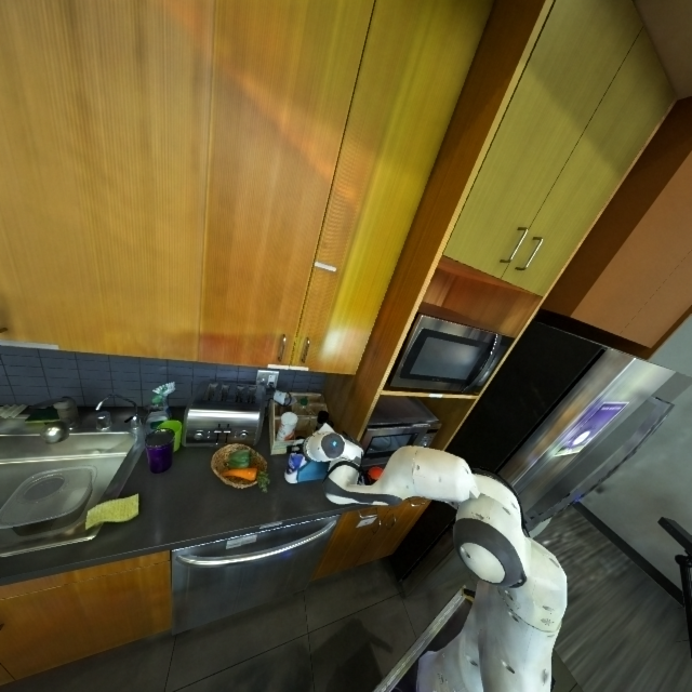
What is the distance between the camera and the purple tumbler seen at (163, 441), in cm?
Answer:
83.6 centimeters
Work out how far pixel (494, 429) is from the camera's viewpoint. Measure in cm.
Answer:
100.4 centimeters
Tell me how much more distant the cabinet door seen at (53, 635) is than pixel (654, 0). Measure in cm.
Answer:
24.0 centimeters
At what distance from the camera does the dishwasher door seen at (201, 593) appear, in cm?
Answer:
85.1 centimeters
